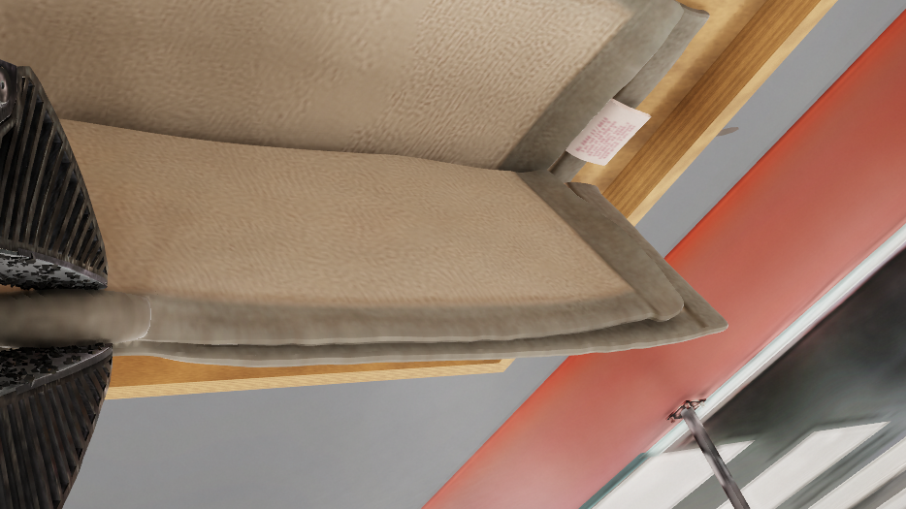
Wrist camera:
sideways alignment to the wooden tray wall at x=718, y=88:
13.7 cm to the right
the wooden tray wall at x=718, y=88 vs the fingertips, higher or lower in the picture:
higher
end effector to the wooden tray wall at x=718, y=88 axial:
21.3 cm
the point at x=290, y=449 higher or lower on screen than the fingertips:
lower
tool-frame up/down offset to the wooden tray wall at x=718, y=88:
8.2 cm up
